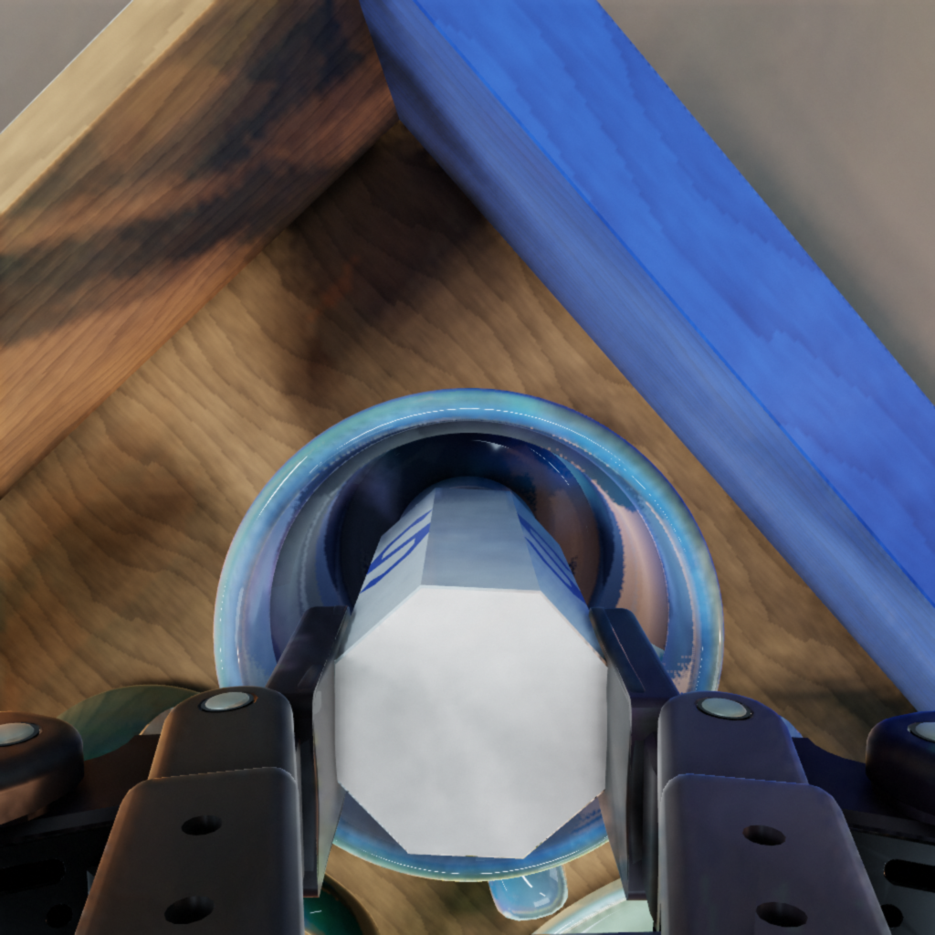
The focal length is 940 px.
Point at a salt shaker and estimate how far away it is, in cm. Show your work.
Pixel: (520, 739)
Opposite edges: (334, 665), (607, 668)
Span in pixels = √((607 - 334)² + (668 - 665)²) = 273 px
Actual span ≈ 3.2 cm
Distance from the camera = focal length · actual span / span in pixels = 940 · 3.2 / 273 = 11.0 cm
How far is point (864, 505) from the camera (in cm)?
10.3
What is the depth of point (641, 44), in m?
0.199
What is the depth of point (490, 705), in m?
0.112
